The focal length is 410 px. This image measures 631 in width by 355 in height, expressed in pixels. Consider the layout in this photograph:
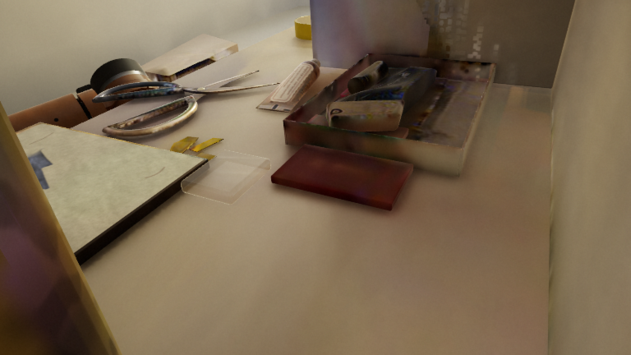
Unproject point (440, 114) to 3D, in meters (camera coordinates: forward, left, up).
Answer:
(0.377, -0.115, 0.058)

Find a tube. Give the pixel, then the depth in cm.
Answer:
[298,80], 43.9 cm

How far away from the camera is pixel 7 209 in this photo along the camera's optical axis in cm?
6.8

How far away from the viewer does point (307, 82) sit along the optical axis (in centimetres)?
44.0

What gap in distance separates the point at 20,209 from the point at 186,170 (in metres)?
0.234

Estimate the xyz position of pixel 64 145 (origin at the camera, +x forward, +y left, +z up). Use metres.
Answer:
(0.349, 0.214, 0.028)

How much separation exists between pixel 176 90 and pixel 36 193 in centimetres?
40.8

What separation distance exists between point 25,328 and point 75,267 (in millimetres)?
17

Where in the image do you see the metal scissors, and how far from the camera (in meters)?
[197, 91], 0.451 meters

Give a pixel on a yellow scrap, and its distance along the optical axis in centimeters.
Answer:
(186,145), 35.3 centimeters

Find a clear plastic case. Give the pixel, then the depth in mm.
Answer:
(219, 177), 286 mm

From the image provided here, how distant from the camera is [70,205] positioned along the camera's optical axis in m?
0.270

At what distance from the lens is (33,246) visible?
7.4 centimetres

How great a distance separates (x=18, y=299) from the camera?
0.071 metres

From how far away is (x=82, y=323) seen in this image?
0.288 feet

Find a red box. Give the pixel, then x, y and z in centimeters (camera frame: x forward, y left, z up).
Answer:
(358, 186), at (27.6, -2.9, -0.6)

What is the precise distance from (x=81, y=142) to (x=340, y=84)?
247mm

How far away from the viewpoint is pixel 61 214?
10.29 inches

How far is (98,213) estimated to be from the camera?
0.855 ft

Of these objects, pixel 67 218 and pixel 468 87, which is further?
pixel 468 87

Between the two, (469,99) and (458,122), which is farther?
(469,99)

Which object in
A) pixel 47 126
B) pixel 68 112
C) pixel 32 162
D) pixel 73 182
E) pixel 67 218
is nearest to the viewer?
pixel 67 218
